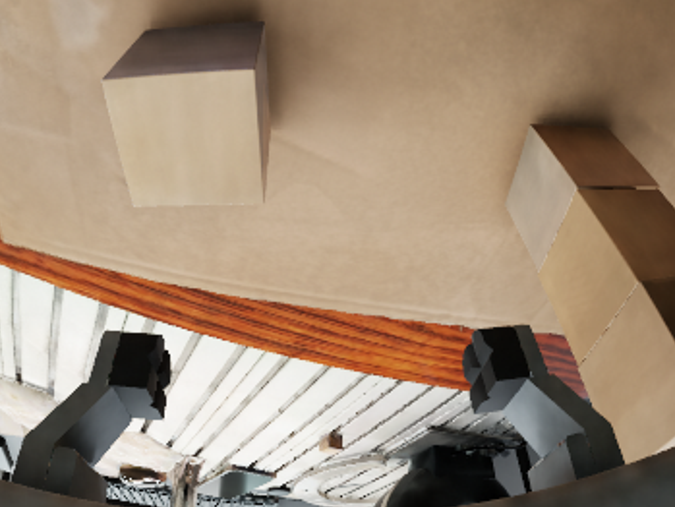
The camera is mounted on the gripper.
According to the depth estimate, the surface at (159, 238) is 28.1 cm from the camera.
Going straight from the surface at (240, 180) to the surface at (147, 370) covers 10.2 cm.
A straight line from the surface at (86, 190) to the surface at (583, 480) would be 27.7 cm long.
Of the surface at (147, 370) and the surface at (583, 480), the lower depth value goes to the surface at (583, 480).
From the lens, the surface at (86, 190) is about 25.0 cm away.
